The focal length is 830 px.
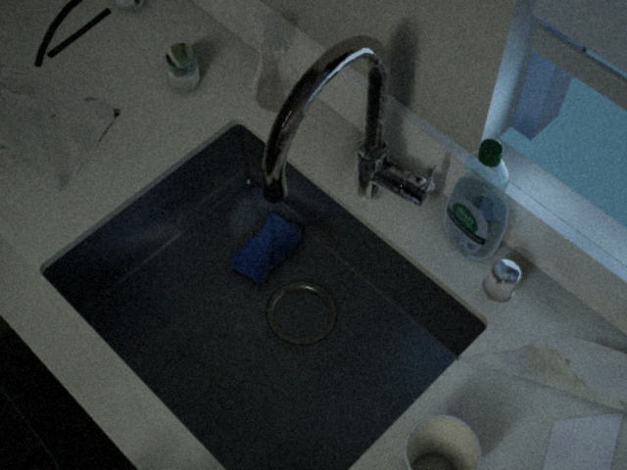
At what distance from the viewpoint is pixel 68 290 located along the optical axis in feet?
4.37

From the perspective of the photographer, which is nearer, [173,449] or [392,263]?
[173,449]

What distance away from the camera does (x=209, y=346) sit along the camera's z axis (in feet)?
4.48

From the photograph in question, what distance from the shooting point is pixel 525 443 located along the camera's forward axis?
1.08 m

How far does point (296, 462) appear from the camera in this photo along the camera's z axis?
1.26 m

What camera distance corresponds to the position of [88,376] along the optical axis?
113.5 cm

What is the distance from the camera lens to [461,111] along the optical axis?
114.1 centimetres

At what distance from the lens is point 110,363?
45.04 inches

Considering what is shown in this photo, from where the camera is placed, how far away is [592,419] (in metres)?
1.09

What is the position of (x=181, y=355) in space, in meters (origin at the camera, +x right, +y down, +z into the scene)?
(-0.214, 0.197, 1.356)

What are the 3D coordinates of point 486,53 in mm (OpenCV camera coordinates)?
(213, -224, 1027)

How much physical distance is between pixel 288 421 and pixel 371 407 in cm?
13.2

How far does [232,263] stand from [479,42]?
1.967ft

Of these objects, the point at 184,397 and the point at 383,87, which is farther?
the point at 184,397

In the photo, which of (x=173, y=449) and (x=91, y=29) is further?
(x=91, y=29)

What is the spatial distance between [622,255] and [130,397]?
68.0 cm

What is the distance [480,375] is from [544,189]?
0.27 metres
